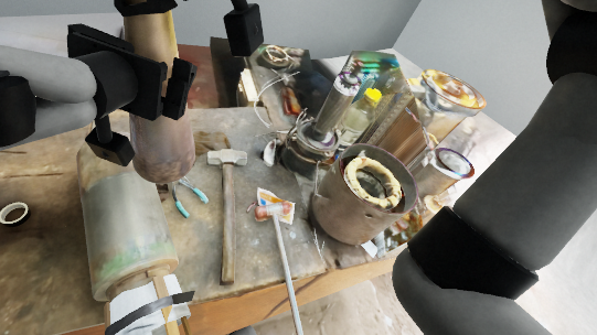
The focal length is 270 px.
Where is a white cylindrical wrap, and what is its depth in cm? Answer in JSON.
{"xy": [134, 333], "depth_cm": 37.0}
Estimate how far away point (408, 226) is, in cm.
68.3
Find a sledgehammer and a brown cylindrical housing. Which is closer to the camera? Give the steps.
Sledgehammer: pixel (219, 160), depth ≈ 69.5 cm
Brown cylindrical housing: pixel (385, 196), depth ≈ 63.1 cm
Comparison: 63.1 < 69.5
Closer: brown cylindrical housing
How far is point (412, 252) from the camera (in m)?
0.28
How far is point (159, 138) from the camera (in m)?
0.39
